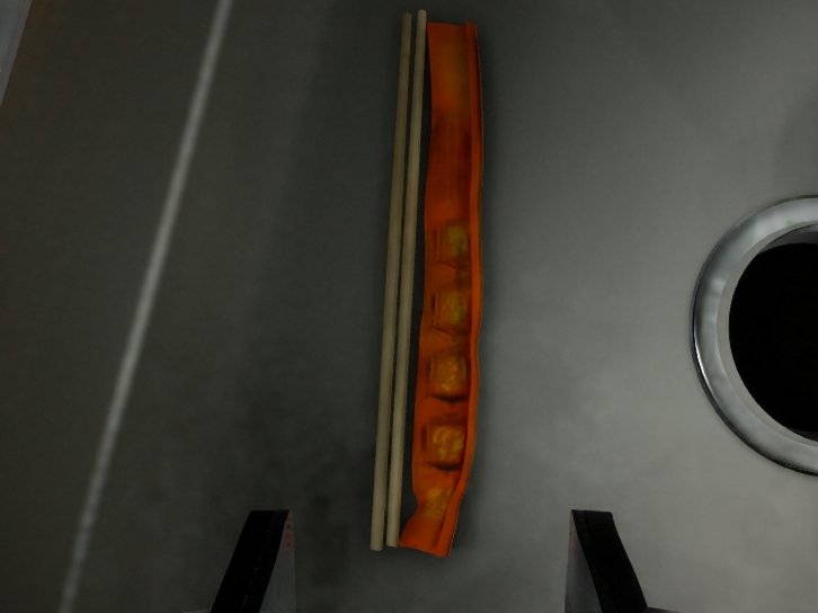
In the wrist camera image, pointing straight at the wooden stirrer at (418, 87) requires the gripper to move up.
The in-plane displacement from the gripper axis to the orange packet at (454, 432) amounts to 1cm to the right and 7cm down.
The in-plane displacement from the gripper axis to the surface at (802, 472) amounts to 15cm to the right and 9cm down.
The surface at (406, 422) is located 22cm from the end effector's fingertips.
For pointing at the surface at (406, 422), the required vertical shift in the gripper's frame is down.
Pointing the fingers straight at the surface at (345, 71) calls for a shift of 4cm to the left and 7cm up.
